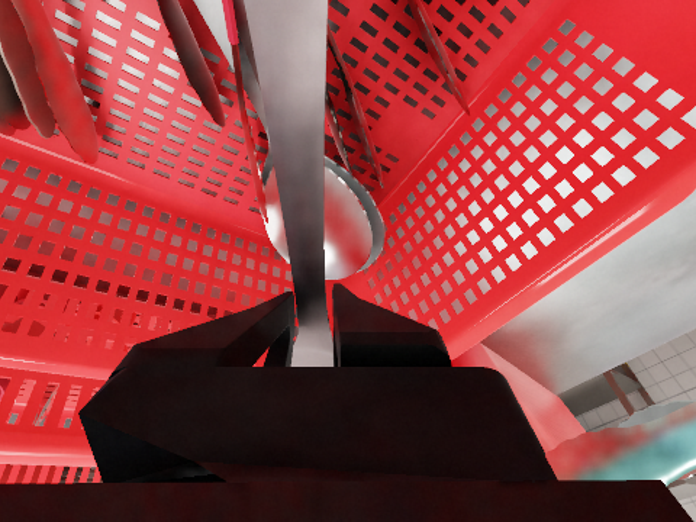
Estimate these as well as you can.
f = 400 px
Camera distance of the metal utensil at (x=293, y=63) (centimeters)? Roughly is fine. About 9 cm from the camera.
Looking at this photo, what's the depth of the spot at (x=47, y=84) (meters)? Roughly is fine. Close to 0.19 m.
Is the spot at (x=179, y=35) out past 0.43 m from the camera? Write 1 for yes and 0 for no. 0
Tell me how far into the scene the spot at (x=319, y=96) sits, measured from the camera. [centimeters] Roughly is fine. That's 9 cm.
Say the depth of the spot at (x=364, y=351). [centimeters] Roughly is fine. It's roughly 7 cm from the lens.
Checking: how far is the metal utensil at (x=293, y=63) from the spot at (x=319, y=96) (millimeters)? 9 mm
